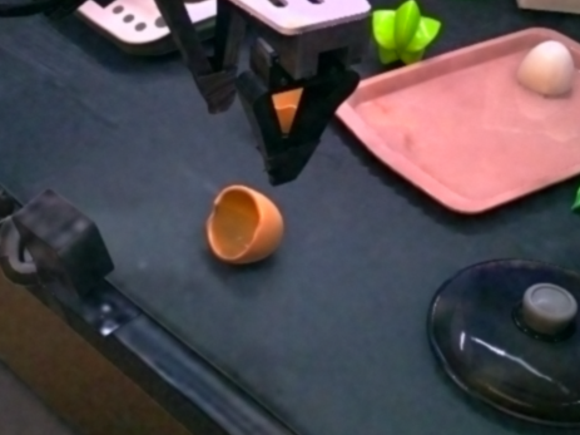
[request] How far does the dark round lid located at (x=540, y=336) lie from the point of view of this shot?
[reply] About 50.7cm.
[request] The white egg located at (x=553, y=69) closer than 96cm to the lens? Yes or no?
[reply] Yes.
[request] The spot at (x=313, y=67) closer than the pink rectangular tray located at (x=480, y=157)? Yes or no?
[reply] Yes.
[request] Estimate how far from the lens the spot at (x=477, y=316) is.
[reply] About 51.9cm.
[request] nearer the camera? the spot at (x=59, y=169) or the spot at (x=415, y=374)
[reply] The spot at (x=415, y=374).
